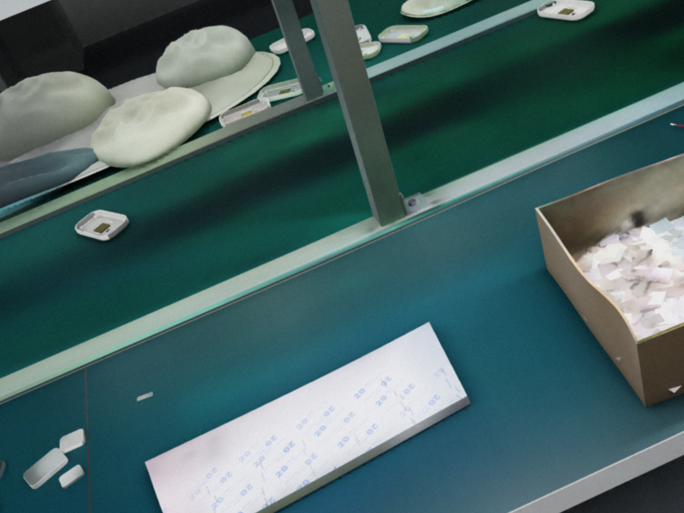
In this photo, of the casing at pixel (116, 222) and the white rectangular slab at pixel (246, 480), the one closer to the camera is the white rectangular slab.
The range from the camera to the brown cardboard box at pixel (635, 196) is 80.4 cm.
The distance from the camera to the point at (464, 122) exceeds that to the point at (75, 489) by 35.1 cm.
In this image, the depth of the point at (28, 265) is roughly 120.4 cm.
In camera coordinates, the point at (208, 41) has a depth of 153.4 cm.
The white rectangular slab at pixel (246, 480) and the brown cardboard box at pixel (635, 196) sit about 49.5 cm from each other.
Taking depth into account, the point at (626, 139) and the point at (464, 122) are 24.8 cm apart.
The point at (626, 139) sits 98.4 cm from the camera.
